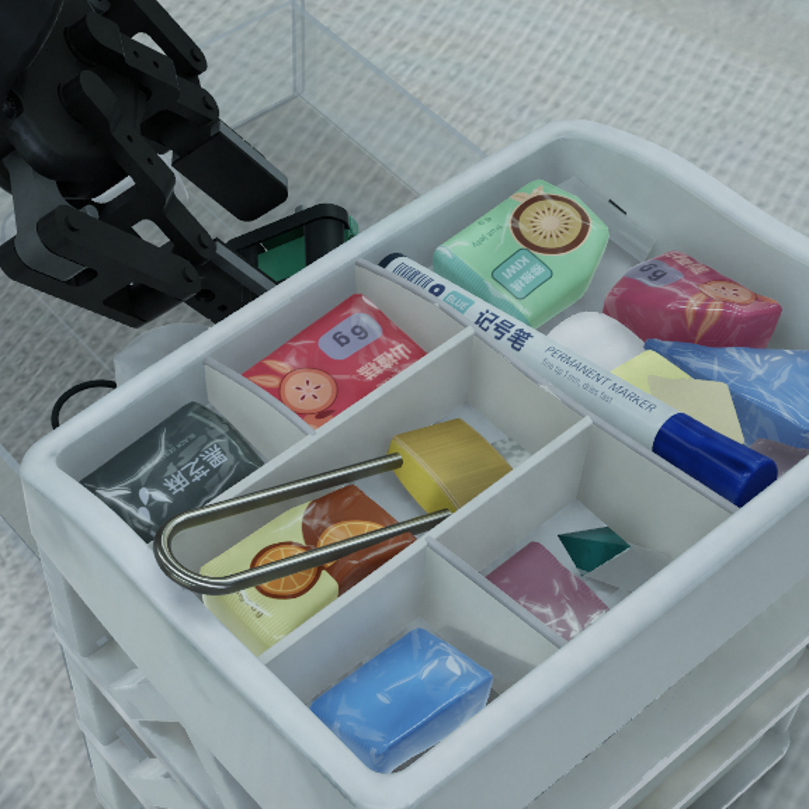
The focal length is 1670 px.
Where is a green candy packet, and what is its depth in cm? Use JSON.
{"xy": [561, 257], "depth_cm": 50.3}
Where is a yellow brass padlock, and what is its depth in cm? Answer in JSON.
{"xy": [426, 472], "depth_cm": 45.3}
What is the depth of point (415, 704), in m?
0.401
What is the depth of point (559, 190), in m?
0.519
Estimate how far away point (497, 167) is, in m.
0.520
